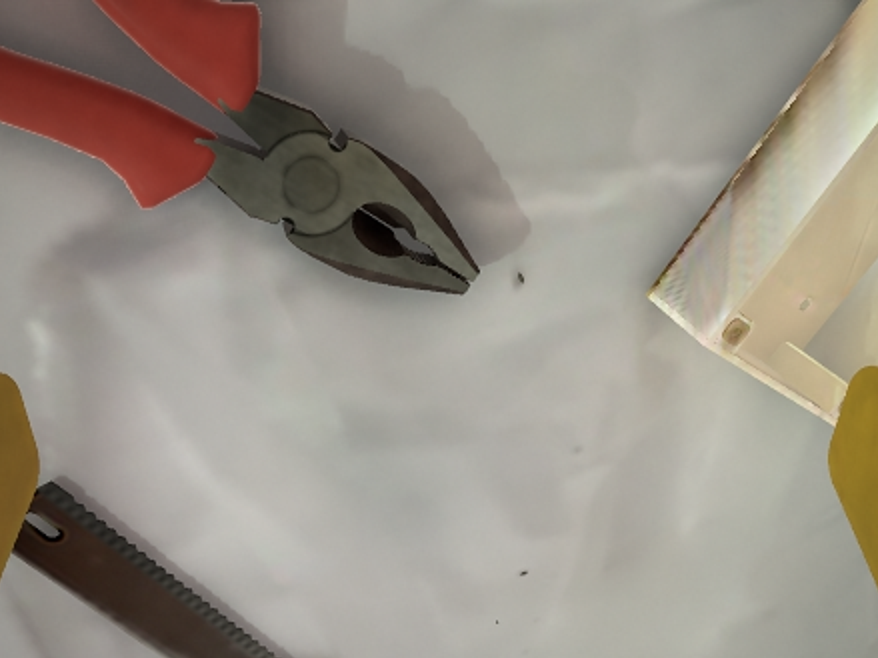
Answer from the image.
- Wrist-cam up/down from the gripper axis toward the red handled pliers at x=191, y=43: up
- tool-frame move to the dark metal blade at x=85, y=557: left 10.3 cm, down 11.5 cm, forward 10.5 cm
- EE-frame vertical error the point at x=87, y=521: down 10.2 cm
- the red handled pliers at x=191, y=43 distance along gripper axis: 10.8 cm
- left or right from the fingertips to the red handled pliers at x=191, y=43: left
- the point at x=87, y=521 lateral position vs fingertips: left 10.0 cm
